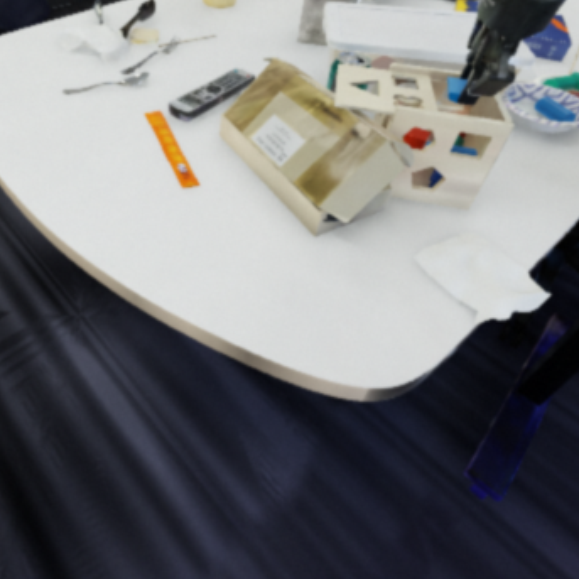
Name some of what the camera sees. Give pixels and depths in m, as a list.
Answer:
- patterned bowl [522, 97]: 0.924 m
- wooden box [459, 176]: 0.665 m
- tissue box [313, 9]: 0.945 m
- container [436, 29]: 0.825 m
- cardboard box [326, 140]: 0.607 m
- white napkin [493, 286]: 0.605 m

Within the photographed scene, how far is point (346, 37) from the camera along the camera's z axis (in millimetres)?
754

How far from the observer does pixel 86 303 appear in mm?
1354

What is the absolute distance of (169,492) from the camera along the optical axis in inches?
44.23

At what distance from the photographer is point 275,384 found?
1331 millimetres

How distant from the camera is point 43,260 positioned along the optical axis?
4.626ft

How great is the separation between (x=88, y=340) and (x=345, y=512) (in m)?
0.755

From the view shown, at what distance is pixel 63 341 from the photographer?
126.7 cm

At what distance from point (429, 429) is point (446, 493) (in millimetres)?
140

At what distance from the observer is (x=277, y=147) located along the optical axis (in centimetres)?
63.7

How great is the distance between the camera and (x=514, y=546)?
1.232m

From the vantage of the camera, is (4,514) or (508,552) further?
(508,552)

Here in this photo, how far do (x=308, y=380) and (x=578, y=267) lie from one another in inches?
54.69

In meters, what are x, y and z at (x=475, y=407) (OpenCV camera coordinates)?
(0.452, 0.277, 1.412)

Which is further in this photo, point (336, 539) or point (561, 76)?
point (336, 539)

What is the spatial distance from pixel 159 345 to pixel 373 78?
0.949 metres

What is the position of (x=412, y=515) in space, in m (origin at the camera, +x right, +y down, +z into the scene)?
(0.244, 0.469, 1.219)

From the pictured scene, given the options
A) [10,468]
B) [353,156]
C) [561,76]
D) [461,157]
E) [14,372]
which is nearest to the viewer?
[353,156]
